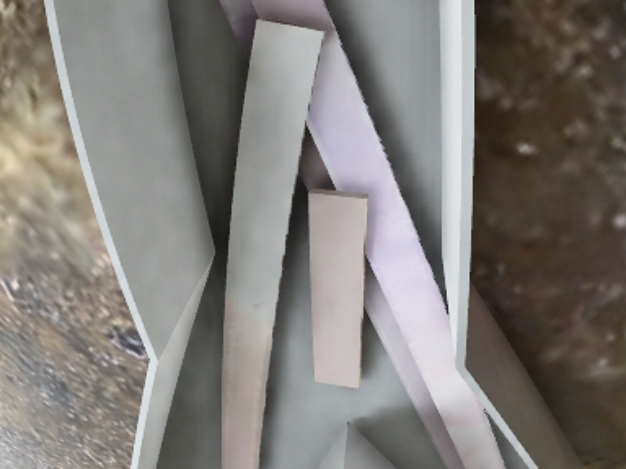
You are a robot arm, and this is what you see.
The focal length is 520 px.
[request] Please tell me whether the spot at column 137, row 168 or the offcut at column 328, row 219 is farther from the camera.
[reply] the offcut at column 328, row 219
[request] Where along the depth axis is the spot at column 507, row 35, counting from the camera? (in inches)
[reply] 4.6 inches
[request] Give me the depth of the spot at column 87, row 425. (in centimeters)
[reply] 22.2 centimeters
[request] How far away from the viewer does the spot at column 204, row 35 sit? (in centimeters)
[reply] 12.6 centimeters
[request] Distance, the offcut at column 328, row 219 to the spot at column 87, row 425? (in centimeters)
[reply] 16.9 centimeters
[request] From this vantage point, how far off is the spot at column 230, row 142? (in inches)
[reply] 5.5 inches
